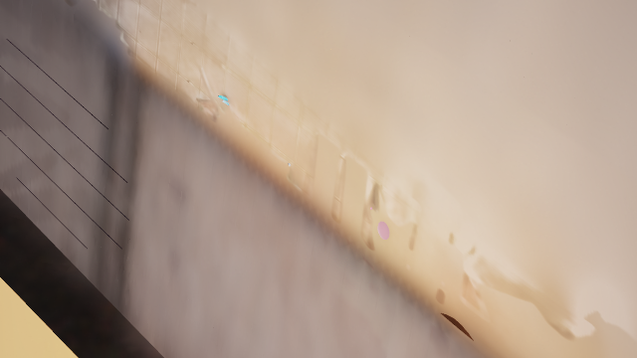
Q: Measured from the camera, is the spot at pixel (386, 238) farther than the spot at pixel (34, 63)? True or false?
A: False.
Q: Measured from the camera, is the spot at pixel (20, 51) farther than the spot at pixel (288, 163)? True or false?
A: True.
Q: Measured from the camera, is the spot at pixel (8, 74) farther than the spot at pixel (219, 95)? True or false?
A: True.
